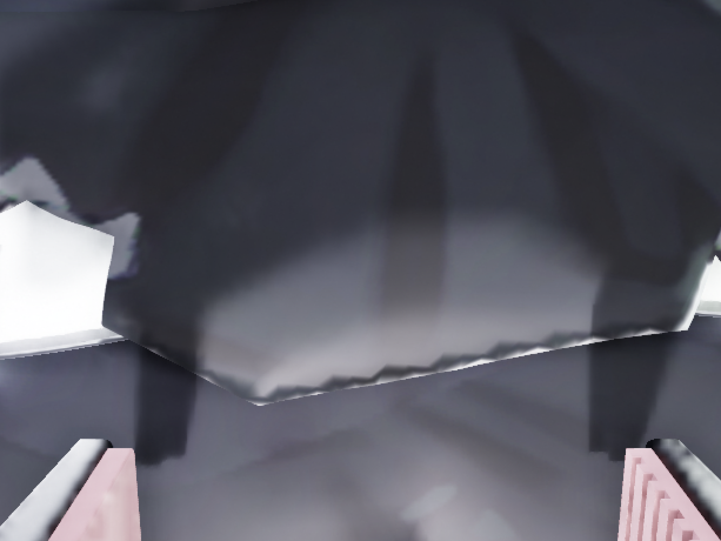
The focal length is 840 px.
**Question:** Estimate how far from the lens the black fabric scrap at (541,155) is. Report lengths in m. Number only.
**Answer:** 0.124

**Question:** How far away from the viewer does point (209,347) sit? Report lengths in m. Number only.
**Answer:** 0.126

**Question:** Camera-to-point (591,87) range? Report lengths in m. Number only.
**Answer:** 0.125

